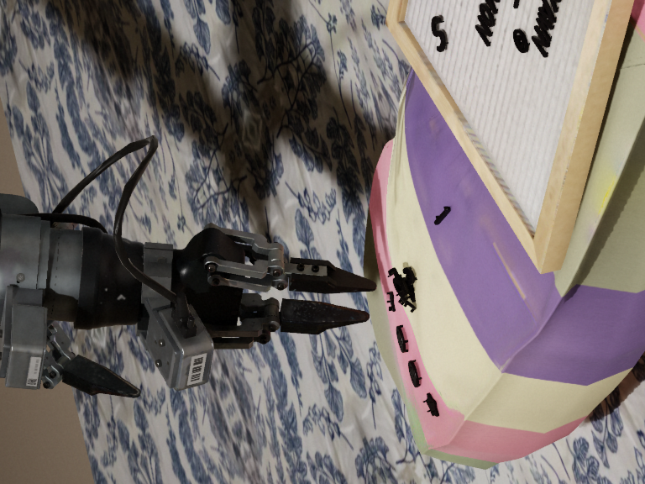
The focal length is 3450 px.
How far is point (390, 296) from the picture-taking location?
237.4 cm

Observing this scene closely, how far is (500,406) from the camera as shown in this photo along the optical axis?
2223 mm

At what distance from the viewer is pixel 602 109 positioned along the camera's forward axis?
1988 millimetres

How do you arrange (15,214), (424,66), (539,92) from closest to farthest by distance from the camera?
(539,92) → (424,66) → (15,214)

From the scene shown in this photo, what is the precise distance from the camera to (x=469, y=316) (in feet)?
7.230

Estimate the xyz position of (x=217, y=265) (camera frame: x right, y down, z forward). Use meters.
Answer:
(-0.070, 0.016, 2.295)

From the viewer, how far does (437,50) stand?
2.151 m

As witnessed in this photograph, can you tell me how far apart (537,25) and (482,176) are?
140mm

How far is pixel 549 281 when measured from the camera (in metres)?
2.109

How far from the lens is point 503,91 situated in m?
2.085

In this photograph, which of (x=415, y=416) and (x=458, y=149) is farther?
(x=415, y=416)

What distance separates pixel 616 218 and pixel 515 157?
3.03 inches

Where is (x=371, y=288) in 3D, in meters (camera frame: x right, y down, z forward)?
(0.033, 0.031, 2.332)

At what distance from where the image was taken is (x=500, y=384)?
2.194 meters

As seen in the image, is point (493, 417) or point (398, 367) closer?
point (493, 417)

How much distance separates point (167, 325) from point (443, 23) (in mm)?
292

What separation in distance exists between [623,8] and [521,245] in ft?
0.822

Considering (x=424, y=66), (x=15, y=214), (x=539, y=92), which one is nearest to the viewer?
(x=539, y=92)

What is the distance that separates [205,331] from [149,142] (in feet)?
0.432

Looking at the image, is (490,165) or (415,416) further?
(415,416)

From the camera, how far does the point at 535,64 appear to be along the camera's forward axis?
203.6 cm

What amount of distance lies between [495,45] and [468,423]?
295 mm

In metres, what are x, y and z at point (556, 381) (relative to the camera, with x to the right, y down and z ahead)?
(0.148, 0.088, 2.181)
